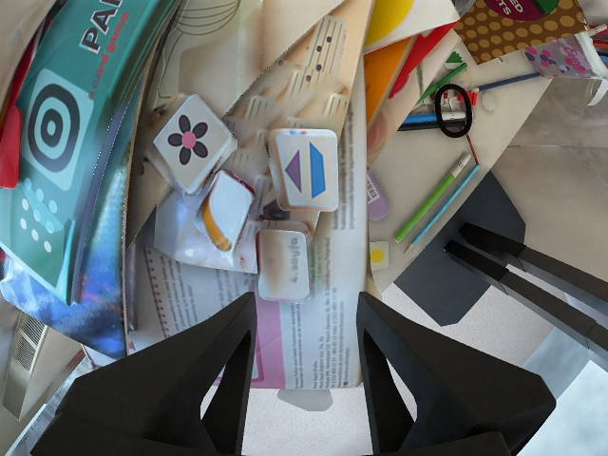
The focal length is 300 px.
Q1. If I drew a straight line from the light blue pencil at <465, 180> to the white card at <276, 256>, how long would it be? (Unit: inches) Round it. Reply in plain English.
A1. Straight-line distance, the light blue pencil at <465, 180> to the white card at <276, 256>: 13 inches.

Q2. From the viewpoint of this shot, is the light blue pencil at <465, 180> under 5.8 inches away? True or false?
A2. false

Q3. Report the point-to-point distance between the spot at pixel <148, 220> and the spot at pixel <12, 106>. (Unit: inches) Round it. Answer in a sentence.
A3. The vector from the spot at pixel <148, 220> to the spot at pixel <12, 106> has a length of 4 inches.

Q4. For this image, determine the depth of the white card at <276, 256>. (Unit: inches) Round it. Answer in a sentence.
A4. The white card at <276, 256> has a depth from the camera of 5 inches.

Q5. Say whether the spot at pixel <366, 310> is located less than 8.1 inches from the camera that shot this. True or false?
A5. true

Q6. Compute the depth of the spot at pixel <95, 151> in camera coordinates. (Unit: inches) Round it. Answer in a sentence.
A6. The spot at pixel <95, 151> sits 4 inches from the camera.

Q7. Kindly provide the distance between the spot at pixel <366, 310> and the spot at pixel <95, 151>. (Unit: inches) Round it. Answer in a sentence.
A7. The spot at pixel <366, 310> and the spot at pixel <95, 151> sit about 5 inches from each other.

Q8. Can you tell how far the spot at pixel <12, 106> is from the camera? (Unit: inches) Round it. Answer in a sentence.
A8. The picture puts the spot at pixel <12, 106> at a depth of 4 inches.

